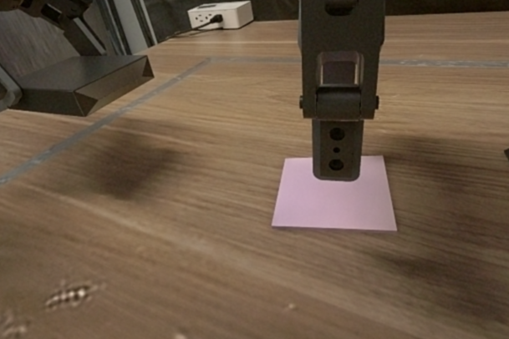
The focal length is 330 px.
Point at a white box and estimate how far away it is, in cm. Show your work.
Location: (223, 12)
Edges: (189, 19), (252, 14)
Apparent span = sqrt((252 - 189)**2 + (19 - 14)**2) = 63 px
True span ~ 15.3 cm
Distance from the camera = focal length * true span / apparent span = 330 * 15.3 / 63 = 80.1 cm
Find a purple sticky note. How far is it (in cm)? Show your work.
Location: (348, 214)
Edges: (279, 190), (390, 194)
Apparent span = sqrt((390 - 279)**2 + (194 - 190)**2) = 111 px
True span ~ 7.7 cm
Distance from the camera = focal length * true span / apparent span = 330 * 7.7 / 111 = 22.9 cm
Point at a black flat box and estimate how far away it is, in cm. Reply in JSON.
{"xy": [102, 75], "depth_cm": 21.7}
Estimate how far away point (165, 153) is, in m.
0.32
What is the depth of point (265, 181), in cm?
25.9
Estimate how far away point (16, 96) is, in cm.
21.9
